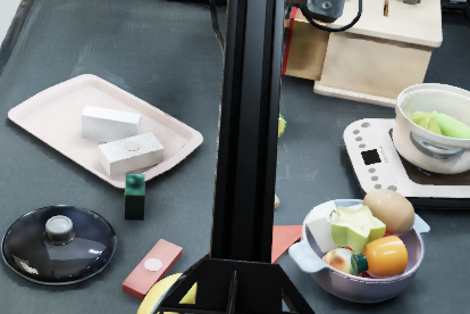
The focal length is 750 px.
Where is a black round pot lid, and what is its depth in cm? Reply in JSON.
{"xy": [77, 231], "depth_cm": 78.5}
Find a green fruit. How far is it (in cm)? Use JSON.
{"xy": [359, 221], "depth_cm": 72.2}
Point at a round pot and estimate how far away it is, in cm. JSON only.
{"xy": [447, 162], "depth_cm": 85.3}
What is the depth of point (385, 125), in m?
0.948
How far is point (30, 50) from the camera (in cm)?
110.8
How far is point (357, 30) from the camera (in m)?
0.990
